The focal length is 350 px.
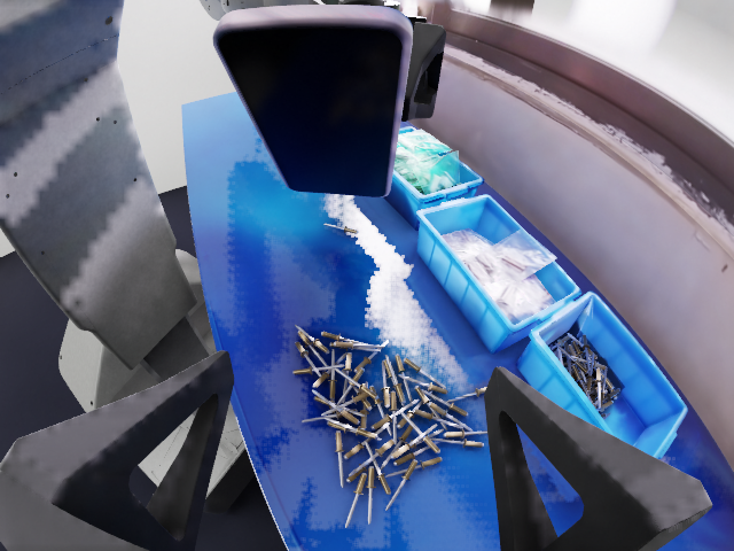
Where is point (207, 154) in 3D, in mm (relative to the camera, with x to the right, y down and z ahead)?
(-250, -189, 485)

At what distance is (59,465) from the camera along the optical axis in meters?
0.036

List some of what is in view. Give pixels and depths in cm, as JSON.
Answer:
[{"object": "black phone", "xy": [302, 67], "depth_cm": 12.3}, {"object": "blue bin", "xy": [461, 280], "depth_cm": 29.6}]

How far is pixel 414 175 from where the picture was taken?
1.229ft

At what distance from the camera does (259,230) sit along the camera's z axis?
14.73 inches

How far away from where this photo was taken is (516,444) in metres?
0.092

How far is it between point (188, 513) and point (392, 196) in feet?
1.217

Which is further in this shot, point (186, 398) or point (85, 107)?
point (85, 107)

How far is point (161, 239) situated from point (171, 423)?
41.1 centimetres

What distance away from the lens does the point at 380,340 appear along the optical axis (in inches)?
11.52

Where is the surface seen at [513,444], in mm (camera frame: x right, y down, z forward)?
(45, 52, 92)

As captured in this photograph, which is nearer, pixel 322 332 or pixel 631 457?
pixel 631 457

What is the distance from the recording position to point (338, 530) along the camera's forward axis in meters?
0.190

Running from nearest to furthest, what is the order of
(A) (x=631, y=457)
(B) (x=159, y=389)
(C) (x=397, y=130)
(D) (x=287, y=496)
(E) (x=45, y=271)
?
(A) (x=631, y=457)
(B) (x=159, y=389)
(C) (x=397, y=130)
(D) (x=287, y=496)
(E) (x=45, y=271)

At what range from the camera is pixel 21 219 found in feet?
0.707

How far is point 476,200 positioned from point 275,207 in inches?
9.04

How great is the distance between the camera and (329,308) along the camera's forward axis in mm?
311

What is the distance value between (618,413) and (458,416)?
159 millimetres
